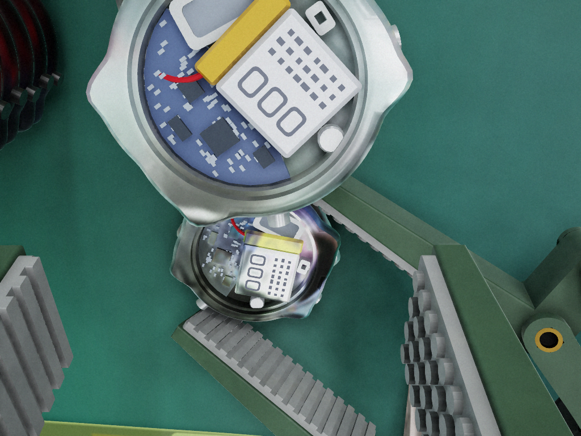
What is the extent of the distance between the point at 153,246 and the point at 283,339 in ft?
0.186

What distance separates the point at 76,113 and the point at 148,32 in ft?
0.293

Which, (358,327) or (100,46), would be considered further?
(358,327)

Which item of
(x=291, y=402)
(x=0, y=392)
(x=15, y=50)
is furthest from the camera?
(x=291, y=402)

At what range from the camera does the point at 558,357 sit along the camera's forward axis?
12.3 cm

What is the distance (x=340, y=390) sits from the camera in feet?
0.645

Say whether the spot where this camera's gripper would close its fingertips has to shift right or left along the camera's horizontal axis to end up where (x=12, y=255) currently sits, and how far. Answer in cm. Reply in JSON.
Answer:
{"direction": "left", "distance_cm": 3.1}

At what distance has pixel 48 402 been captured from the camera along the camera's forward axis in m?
0.080

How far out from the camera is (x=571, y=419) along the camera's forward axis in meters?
0.138

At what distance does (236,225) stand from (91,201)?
0.169 feet

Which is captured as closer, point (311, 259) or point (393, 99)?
point (393, 99)

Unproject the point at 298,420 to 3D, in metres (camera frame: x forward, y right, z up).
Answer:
(0.152, 0.002, -0.058)

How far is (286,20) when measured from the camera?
0.079m

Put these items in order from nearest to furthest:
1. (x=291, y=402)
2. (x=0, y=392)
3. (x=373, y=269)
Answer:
(x=0, y=392)
(x=291, y=402)
(x=373, y=269)

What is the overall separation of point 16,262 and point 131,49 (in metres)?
0.036

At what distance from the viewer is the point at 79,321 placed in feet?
0.611

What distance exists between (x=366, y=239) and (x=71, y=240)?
0.328 ft

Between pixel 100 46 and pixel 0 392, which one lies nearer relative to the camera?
pixel 0 392

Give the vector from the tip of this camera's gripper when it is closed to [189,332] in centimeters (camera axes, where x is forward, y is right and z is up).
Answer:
(7.3, -2.1, -2.2)

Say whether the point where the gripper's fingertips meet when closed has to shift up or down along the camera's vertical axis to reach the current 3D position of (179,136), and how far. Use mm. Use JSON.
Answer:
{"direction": "up", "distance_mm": 27}

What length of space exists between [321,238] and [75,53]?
0.090m

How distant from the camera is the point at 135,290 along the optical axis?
0.597ft

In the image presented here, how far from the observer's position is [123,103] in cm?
8.3

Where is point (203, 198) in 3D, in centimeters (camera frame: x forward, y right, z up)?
(8.9, -1.5, 0.3)

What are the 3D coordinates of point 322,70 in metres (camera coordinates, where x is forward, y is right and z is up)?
(0.082, 0.005, 0.023)

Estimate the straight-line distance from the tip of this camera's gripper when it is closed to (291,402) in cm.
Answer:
8.0

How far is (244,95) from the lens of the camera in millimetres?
83
